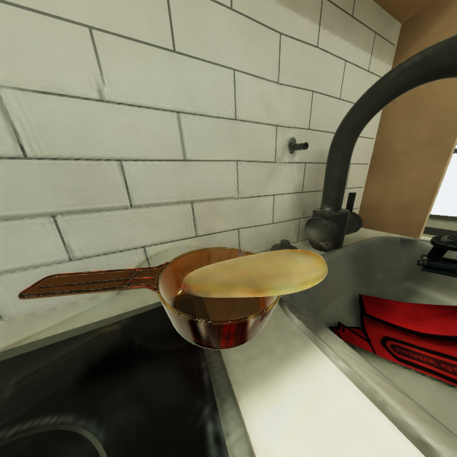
[request] How long would the yellow oblong toy food be if I held it up to a ruler?
[reply] ~88 millimeters.
[request] How wide must the gripper open to fit around the yellow oblong toy food?
[reply] ~23 millimeters.
[request] Do you think the yellow oblong toy food or the tap lever is closer to the camera?
[reply] The yellow oblong toy food.
